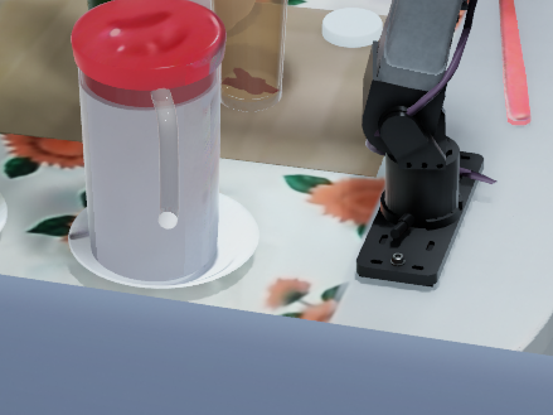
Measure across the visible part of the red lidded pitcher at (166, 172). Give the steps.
Physical size ≈ 10.9 cm
Opposite edges: (85, 176), (219, 171)
Apparent size = sqrt((219 - 85)^2 + (176 - 171)^2) = 134 px
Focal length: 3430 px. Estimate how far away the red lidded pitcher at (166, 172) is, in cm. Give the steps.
Distance from the camera = focal length * physical size / apparent size = 3430 * 10.9 / 134 = 279.0 cm
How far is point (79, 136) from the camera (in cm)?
304.3
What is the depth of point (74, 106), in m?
3.09
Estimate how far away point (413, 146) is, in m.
2.83
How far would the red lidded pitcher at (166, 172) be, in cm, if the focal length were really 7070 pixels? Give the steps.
Distance from the camera = focal length * physical size / apparent size = 7070 * 10.9 / 134 = 575.1 cm
